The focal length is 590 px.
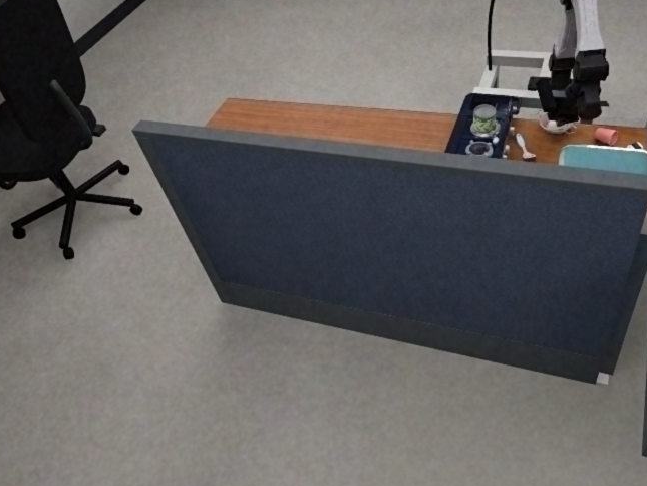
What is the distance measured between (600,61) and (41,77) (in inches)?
80.86

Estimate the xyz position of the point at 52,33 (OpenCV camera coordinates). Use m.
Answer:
(-1.081, -0.839, 2.422)

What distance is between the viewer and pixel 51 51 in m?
2.432

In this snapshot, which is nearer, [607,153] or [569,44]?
[607,153]

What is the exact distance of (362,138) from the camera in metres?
1.891

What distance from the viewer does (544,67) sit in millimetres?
1966

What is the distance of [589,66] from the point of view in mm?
1449

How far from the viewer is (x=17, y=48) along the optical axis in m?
2.242

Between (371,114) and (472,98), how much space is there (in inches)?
13.23

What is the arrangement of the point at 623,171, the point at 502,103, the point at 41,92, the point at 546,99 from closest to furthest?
the point at 623,171
the point at 546,99
the point at 502,103
the point at 41,92

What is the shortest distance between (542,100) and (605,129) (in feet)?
0.799

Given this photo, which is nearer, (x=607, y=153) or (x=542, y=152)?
(x=607, y=153)

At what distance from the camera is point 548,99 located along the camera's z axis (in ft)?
5.082

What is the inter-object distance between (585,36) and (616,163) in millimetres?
340

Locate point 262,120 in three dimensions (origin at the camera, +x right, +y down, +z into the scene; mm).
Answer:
(-211, -423, 2057)

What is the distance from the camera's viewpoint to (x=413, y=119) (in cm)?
190.6

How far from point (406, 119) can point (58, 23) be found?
60.08 inches

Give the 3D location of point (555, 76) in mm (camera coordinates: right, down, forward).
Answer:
(743, -533, 1843)

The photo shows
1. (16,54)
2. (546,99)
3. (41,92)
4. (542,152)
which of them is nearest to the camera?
(546,99)

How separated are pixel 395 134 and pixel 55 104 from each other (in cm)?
149.4

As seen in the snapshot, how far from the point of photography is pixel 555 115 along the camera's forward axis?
5.239 feet

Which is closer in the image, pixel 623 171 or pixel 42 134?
pixel 623 171

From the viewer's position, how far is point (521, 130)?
1.775 metres
